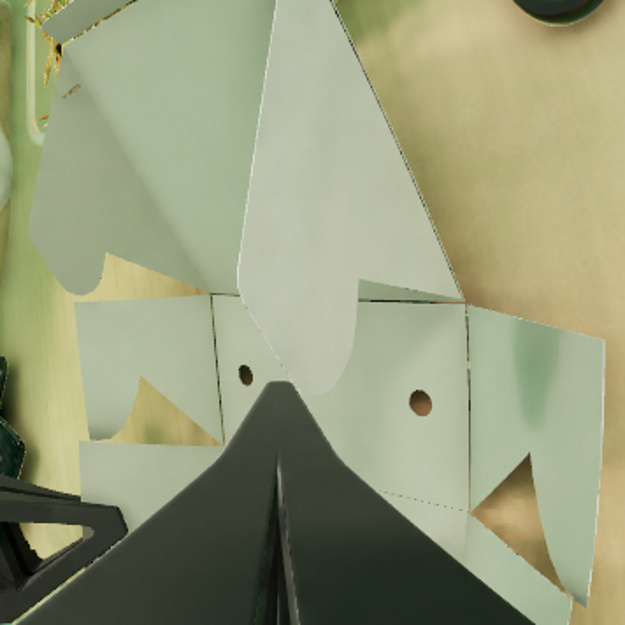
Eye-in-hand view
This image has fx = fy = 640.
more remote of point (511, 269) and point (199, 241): Point (199, 241)
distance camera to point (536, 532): 18.8 centimeters
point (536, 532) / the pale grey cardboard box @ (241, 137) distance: 15.7 centimeters
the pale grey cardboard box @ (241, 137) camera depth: 19.7 centimeters
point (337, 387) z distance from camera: 23.4 centimeters
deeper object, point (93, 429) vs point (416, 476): Point (93, 429)
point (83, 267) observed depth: 27.3 centimeters
